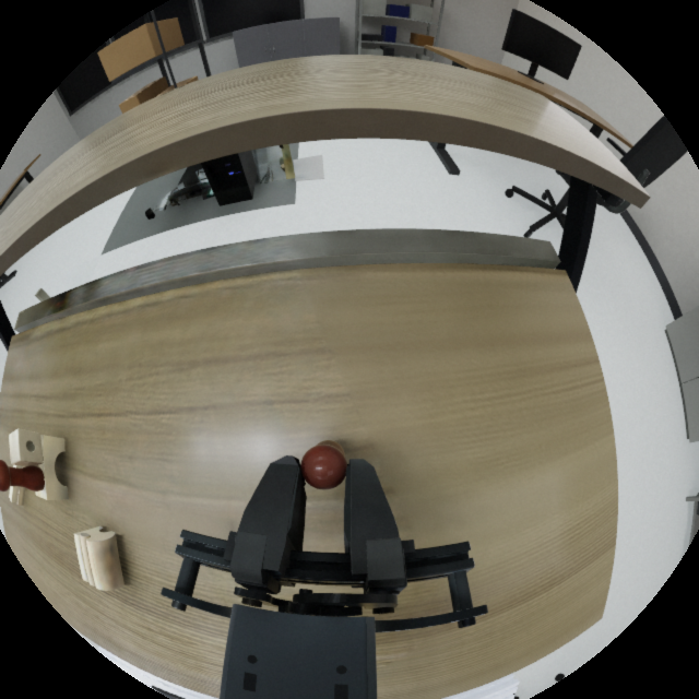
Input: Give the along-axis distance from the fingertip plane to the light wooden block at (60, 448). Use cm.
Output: 1 centimetre
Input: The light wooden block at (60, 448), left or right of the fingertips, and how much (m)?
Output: 0.27 metres to the left
